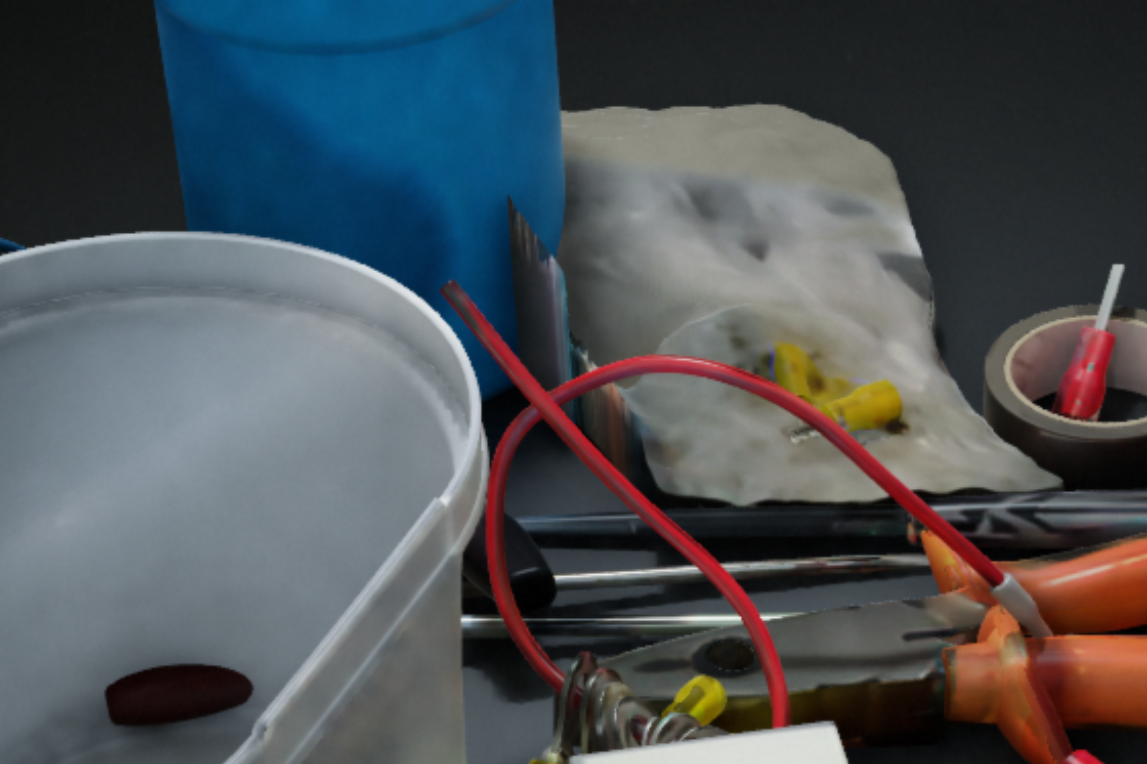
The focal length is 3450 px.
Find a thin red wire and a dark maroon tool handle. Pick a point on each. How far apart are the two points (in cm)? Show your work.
Thin red wire: pixel (701, 701), depth ~ 67.7 cm
Dark maroon tool handle: pixel (130, 707), depth ~ 71.0 cm
Offset across the image ~ 11.8 cm
Depth offset = 71.0 - 67.7 = 3.3 cm
Total distance = sqrt(offset across the image**2 + depth offset**2) = sqrt(11.8**2 + 3.3**2) = 12.3 cm
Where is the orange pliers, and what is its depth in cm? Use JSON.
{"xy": [984, 678], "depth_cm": 69.6}
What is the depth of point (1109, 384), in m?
0.81
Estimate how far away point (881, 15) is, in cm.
94.7
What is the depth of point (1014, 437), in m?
0.77
